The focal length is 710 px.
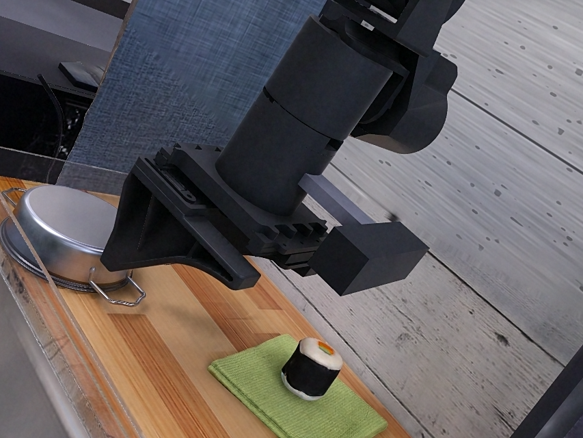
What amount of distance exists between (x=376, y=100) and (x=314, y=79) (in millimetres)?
60

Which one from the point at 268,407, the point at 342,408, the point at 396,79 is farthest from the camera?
the point at 342,408

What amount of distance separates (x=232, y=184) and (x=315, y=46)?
9.1 cm

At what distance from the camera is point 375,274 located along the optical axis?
37.7cm

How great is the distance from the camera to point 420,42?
0.375 m

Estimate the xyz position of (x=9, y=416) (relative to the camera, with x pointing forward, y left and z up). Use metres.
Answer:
(0.495, 0.195, -0.137)

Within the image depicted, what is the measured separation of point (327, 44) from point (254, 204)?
9.8 cm

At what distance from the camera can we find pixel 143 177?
41.2cm

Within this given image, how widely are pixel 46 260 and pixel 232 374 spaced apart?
0.145 meters

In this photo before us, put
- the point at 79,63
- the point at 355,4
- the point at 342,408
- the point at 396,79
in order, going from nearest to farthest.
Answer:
the point at 355,4, the point at 396,79, the point at 342,408, the point at 79,63

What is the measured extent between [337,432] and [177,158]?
214 mm

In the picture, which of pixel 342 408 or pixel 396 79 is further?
pixel 342 408

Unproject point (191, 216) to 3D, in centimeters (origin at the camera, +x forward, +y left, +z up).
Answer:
(40.4, 5.7, 0.1)

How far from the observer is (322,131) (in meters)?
0.392

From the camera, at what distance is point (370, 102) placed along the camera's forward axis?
40.0cm

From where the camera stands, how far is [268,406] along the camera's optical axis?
46.7 cm

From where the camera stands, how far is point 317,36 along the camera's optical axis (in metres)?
0.378

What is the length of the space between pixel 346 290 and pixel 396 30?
0.440 feet

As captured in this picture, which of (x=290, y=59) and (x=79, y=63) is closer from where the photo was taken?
(x=290, y=59)

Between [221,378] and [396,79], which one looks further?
[221,378]

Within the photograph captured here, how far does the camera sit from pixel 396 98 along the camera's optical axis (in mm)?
426

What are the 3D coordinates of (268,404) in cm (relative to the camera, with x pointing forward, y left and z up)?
(46.8, 1.5, -12.2)

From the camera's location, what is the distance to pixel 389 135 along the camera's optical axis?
1.418 feet
